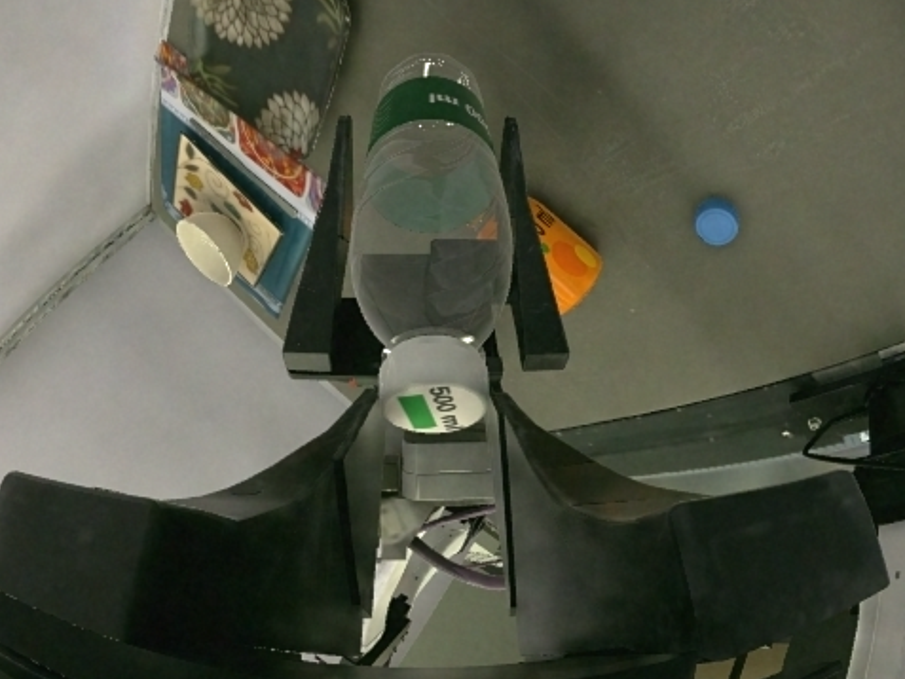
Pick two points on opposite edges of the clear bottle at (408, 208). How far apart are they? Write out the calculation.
Actual span ≈ 5.7 cm
Endpoints: (354, 208), (508, 208)
Span in pixels = 508 - 354 = 154 px
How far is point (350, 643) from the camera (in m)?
0.086
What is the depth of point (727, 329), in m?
0.349
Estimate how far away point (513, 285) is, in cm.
23.2
